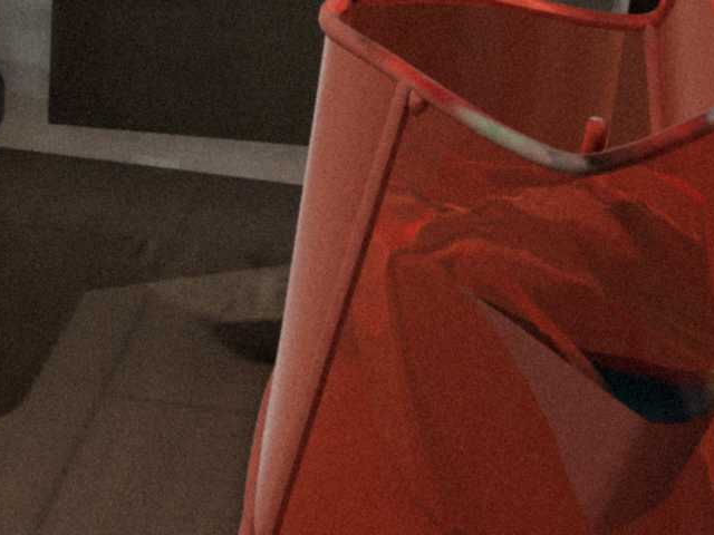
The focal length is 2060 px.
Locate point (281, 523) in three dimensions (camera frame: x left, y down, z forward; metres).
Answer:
(0.045, 0.151, 1.219)

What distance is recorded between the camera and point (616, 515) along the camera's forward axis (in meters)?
1.176

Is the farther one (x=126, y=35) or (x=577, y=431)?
(x=126, y=35)

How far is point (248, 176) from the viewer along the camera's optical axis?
71.70 inches

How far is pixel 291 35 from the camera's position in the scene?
1.685m

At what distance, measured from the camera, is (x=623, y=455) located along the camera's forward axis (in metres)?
1.140

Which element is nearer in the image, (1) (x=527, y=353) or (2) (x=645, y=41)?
(1) (x=527, y=353)

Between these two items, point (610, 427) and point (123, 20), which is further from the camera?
point (123, 20)

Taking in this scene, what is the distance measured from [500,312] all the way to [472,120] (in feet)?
0.363

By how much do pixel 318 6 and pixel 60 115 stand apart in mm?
234

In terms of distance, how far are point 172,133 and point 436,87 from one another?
2.130ft

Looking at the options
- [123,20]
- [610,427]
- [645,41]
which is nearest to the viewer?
[610,427]

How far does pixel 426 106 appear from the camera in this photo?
3.631ft

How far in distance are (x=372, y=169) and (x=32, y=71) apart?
2.269 feet

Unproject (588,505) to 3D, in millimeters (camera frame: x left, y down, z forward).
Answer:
(-132, 136, 1179)

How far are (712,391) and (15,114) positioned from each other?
2.841ft

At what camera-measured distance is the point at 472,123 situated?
1.091 m

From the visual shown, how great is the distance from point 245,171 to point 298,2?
0.661ft

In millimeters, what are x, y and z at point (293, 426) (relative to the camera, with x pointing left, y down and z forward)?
(37, 92, 1195)

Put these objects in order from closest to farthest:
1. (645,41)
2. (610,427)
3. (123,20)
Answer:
(610,427), (645,41), (123,20)

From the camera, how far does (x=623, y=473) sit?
114.8 centimetres

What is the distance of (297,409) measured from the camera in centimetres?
119.2

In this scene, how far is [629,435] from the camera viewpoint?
1.128 m
